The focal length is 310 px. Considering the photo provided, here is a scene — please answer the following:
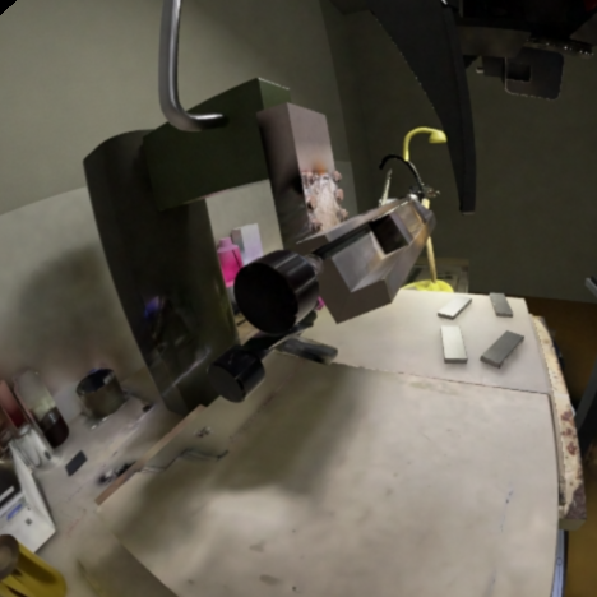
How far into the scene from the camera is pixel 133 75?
1.738 ft

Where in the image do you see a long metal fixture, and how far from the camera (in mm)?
(362, 254), 185 mm

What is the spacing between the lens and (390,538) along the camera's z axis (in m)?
0.126

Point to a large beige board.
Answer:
[301,512]

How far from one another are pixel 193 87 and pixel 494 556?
1.022 meters

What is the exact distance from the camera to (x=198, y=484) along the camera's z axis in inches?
7.31

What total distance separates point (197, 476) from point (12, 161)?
616 mm

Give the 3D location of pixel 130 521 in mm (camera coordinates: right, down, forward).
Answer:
(-123, 153, 154)

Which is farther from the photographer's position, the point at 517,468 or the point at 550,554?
the point at 517,468

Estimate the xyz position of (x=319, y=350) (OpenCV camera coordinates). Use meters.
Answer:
(0.011, 0.027, 0.158)

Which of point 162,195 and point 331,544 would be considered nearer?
point 331,544

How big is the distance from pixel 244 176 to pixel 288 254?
178 millimetres

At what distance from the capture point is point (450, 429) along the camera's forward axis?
0.637 feet

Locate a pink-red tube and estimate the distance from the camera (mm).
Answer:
(12, 406), 340 mm

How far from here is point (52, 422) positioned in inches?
15.23

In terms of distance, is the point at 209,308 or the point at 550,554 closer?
the point at 550,554

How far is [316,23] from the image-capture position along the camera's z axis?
1.228 m

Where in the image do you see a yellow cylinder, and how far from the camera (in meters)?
(60,577), 0.161 meters

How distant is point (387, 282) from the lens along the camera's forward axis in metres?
0.148

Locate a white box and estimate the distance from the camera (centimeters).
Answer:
(26, 513), 19.8 centimeters

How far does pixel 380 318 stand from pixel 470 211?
314 mm

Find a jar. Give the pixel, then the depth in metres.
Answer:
[33, 390], 0.364 metres

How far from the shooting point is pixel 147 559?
0.411 feet
